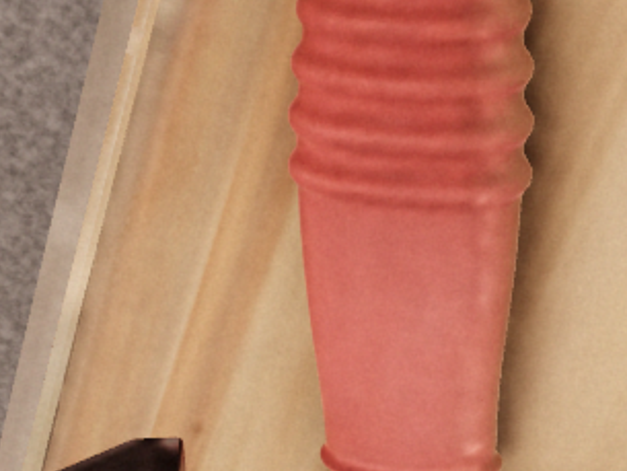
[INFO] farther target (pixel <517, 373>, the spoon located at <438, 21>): pixel <517, 373>
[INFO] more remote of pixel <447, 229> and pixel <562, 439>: pixel <562, 439>
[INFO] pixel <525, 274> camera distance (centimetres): 14.9
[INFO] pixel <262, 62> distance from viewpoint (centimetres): 13.9
